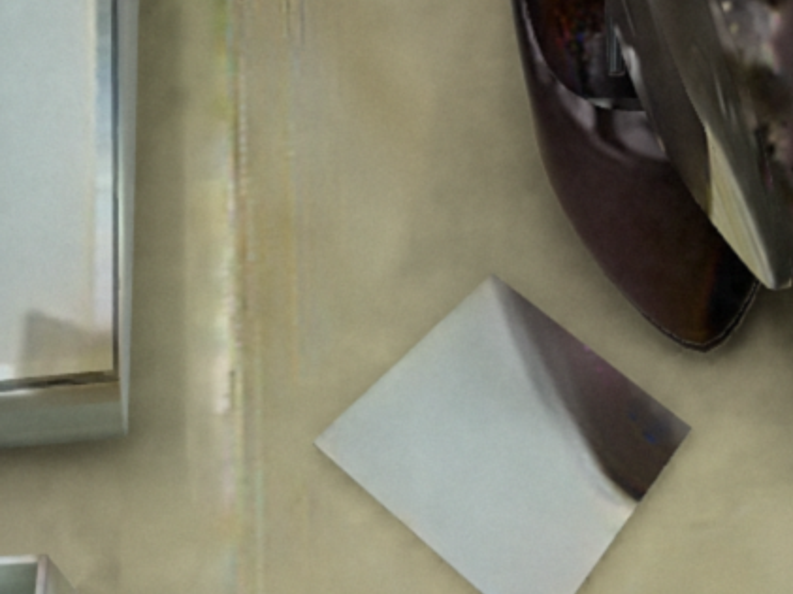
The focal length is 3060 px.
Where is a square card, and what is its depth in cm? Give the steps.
Pixel: (505, 466)
Opposite edges: (407, 352), (615, 536)
Span in pixels = √((615 − 407)² + (536 − 352)²) = 278 px
True span ≈ 8.6 cm
Depth = focal length × true span / span in pixels = 3060 × 8.6 / 278 = 94.7 cm
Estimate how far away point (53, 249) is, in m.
0.869
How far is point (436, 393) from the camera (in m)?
0.917
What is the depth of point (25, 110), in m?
0.888
